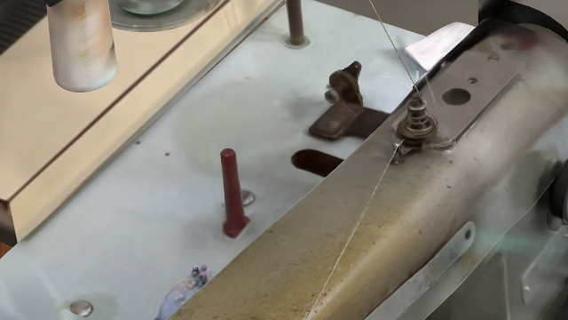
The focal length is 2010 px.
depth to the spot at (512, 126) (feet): 4.1
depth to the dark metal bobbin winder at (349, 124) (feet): 5.2
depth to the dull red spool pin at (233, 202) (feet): 4.9
